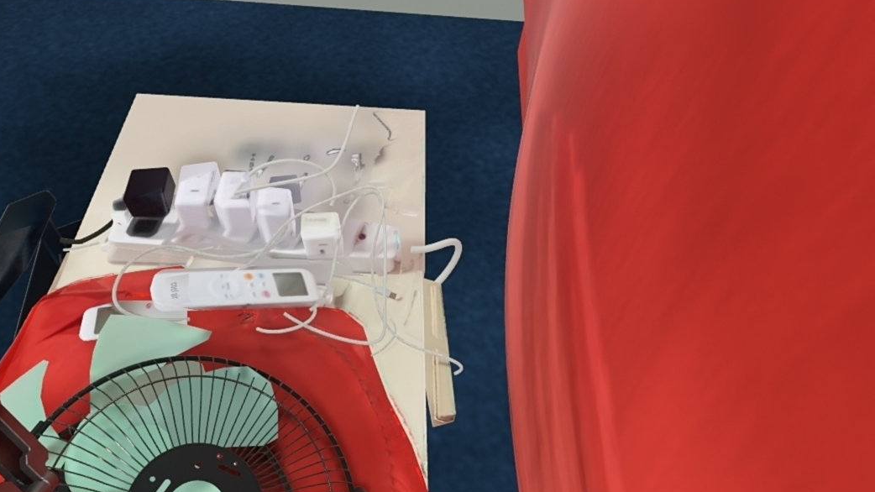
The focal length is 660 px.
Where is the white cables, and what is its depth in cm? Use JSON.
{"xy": [194, 251], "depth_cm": 65.5}
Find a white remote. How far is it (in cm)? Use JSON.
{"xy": [219, 295], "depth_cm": 63.8}
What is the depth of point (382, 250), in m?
0.685
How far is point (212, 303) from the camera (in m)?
0.640
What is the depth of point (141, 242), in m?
0.708
